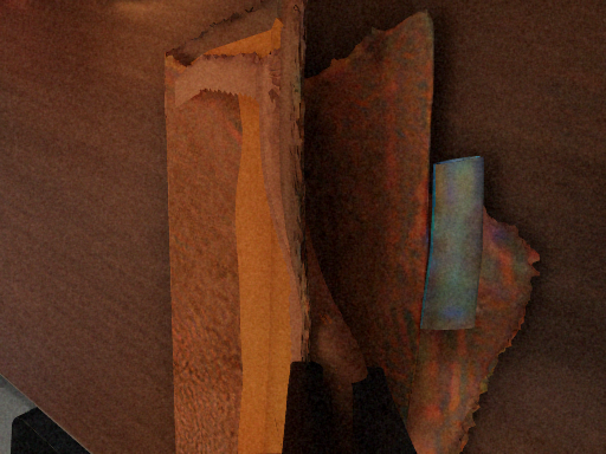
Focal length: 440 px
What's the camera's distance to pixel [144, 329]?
approximately 0.17 m
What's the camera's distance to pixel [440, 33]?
approximately 0.10 m
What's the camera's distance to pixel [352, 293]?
approximately 0.12 m
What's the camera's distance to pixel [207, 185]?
approximately 0.13 m
